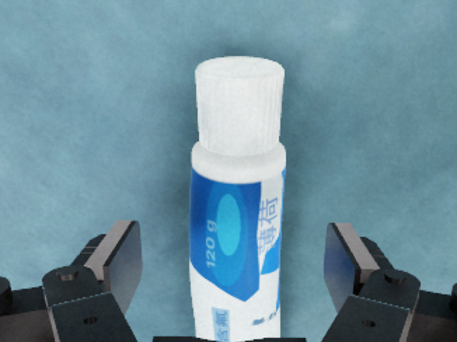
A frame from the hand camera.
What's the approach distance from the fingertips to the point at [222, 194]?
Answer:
0.6 cm.
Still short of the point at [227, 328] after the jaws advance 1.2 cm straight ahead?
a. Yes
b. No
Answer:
a
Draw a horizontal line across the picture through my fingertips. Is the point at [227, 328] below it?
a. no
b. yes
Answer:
b
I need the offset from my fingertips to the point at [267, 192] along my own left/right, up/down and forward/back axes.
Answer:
1.2 cm to the right / 1.7 cm up / 0.8 cm forward.
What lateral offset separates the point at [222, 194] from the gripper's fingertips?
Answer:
0.4 cm to the left.
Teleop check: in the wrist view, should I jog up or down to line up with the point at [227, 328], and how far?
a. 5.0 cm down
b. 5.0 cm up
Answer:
a
